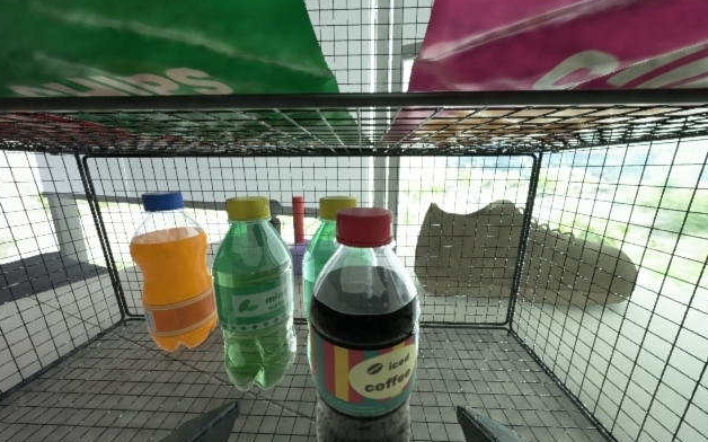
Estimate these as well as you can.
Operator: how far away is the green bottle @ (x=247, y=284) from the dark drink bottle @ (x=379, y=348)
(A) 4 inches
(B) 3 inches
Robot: (A) 4 inches
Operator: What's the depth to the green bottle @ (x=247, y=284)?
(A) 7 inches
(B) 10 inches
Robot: (A) 7 inches
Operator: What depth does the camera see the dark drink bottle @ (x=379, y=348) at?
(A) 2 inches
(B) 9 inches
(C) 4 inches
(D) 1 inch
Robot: (C) 4 inches
